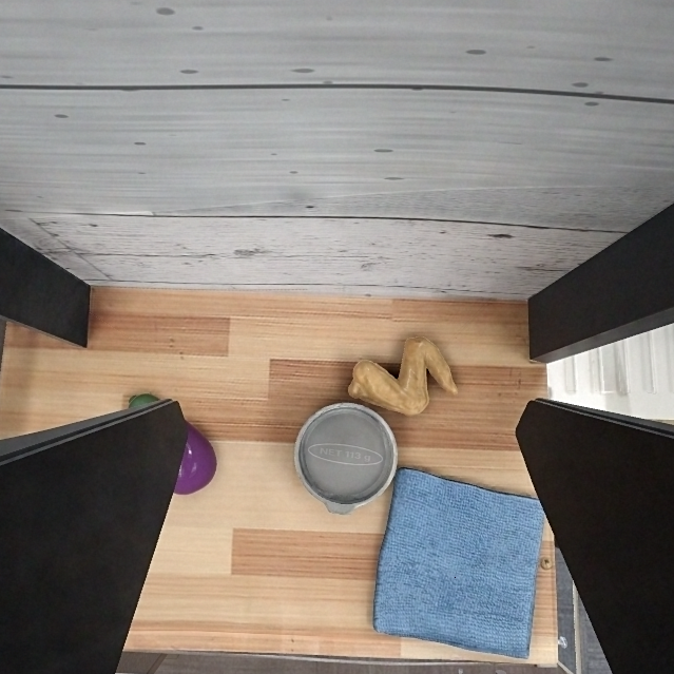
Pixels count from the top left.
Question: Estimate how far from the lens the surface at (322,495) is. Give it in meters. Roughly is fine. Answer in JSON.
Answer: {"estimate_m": 0.30}

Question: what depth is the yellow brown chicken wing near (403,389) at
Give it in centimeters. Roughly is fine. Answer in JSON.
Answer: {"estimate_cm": 32}

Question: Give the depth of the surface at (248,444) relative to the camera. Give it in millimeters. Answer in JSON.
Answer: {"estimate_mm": 329}

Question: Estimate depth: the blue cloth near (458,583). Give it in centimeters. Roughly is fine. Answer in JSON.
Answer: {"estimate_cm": 31}

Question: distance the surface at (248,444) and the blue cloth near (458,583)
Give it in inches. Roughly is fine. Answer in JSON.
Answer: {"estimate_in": 7}

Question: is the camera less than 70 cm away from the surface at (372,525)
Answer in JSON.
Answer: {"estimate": true}

